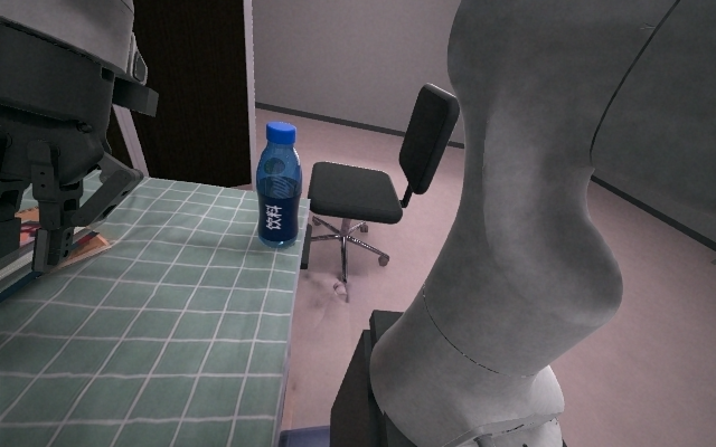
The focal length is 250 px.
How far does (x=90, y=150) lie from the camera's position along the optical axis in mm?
197

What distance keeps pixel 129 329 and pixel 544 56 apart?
1.477 ft

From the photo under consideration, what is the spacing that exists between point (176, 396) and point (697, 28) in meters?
0.418

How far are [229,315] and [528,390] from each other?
34.0cm

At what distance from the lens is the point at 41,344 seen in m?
0.267

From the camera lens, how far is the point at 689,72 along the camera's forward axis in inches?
3.24

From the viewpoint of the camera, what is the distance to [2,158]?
0.180 meters

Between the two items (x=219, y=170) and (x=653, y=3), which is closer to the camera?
(x=653, y=3)

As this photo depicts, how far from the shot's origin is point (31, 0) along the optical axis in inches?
5.90

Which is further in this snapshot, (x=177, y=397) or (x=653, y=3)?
(x=177, y=397)

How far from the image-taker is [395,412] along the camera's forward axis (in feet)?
0.831

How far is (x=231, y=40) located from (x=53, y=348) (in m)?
1.250

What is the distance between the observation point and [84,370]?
0.845ft

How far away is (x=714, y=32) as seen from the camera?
0.252ft

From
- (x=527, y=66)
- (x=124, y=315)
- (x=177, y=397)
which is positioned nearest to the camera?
(x=527, y=66)

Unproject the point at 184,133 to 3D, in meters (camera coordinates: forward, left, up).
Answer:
(1.146, 0.797, 0.413)

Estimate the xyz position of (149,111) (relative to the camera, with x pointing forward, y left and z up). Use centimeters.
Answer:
(25.8, 21.6, 11.6)
